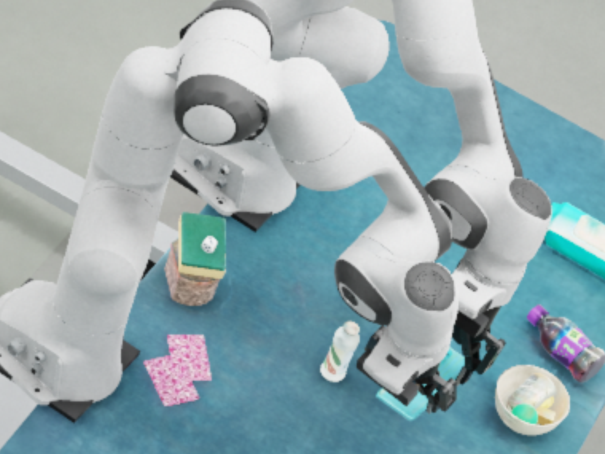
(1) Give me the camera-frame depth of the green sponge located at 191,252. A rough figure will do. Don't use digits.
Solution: Three hundred eighty-eight centimetres.
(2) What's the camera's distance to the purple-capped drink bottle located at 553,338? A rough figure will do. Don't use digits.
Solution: Four hundred four centimetres.
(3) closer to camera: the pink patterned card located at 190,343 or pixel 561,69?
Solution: The pink patterned card located at 190,343.
